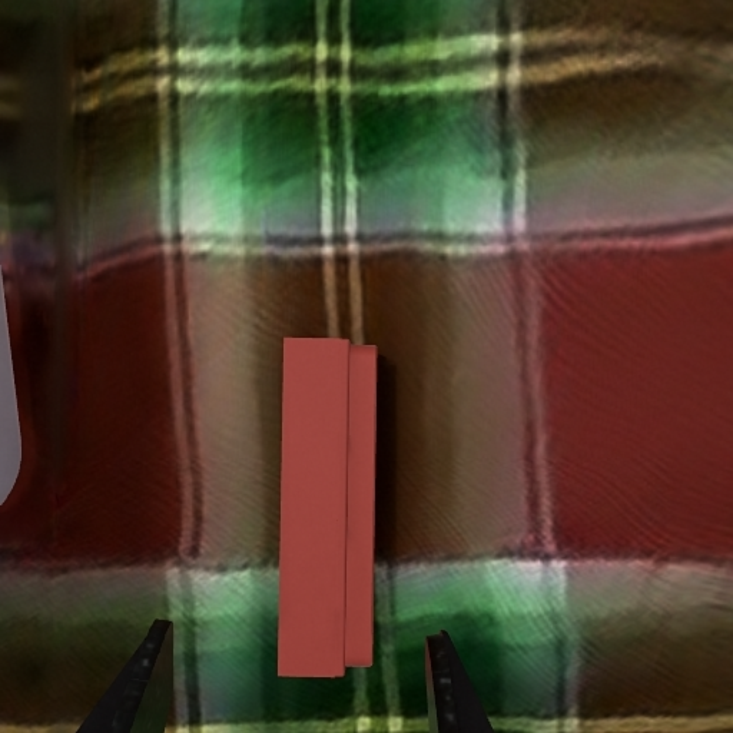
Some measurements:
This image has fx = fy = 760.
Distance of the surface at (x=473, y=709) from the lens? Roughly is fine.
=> The surface at (x=473, y=709) sits about 11 centimetres away.
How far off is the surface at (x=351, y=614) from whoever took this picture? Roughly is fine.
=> It's roughly 15 centimetres from the lens.
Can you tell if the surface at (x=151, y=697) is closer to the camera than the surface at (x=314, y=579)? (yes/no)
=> yes
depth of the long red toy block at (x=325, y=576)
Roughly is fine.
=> Roughly 15 centimetres from the viewpoint.
